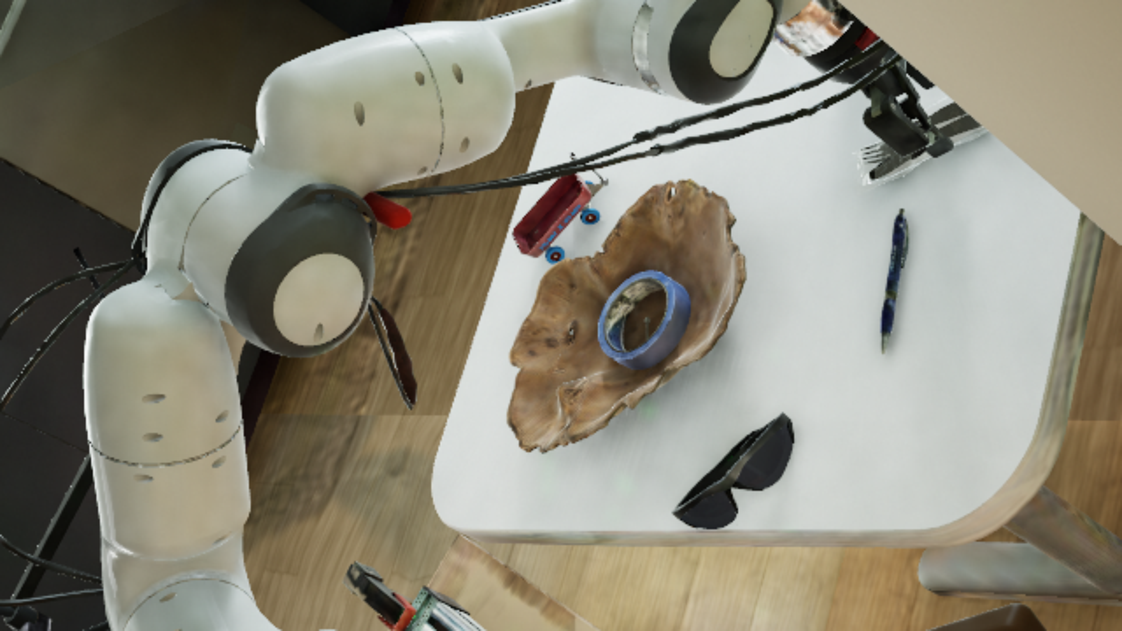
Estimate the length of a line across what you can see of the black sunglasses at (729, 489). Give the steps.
True size ≈ 12.6 cm
Edge pixels: (692, 527), (792, 427)
Size in pixels = sqrt((792 - 692)^2 + (527 - 427)^2) = 141 px
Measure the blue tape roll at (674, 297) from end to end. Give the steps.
True size ≈ 9.4 cm
Edge pixels: (616, 360), (671, 279)
Size in pixels = sqrt((671 - 616)^2 + (360 - 279)^2) = 98 px
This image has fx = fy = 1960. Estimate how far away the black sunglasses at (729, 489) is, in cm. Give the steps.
Distance from the camera = focal length * true size / size in pixels = 1960 * 12.6 / 141 = 175.1 cm
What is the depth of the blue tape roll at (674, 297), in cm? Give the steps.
Distance from the camera = focal length * true size / size in pixels = 1960 * 9.4 / 98 = 188.0 cm
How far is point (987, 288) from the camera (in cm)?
162.6
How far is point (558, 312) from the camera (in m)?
1.98
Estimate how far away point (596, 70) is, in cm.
159.6
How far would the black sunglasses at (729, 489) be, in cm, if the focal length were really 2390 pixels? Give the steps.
Distance from the camera = focal length * true size / size in pixels = 2390 * 12.6 / 141 = 213.6 cm
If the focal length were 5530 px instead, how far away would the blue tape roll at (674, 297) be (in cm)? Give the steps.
Distance from the camera = focal length * true size / size in pixels = 5530 * 9.4 / 98 = 530.4 cm
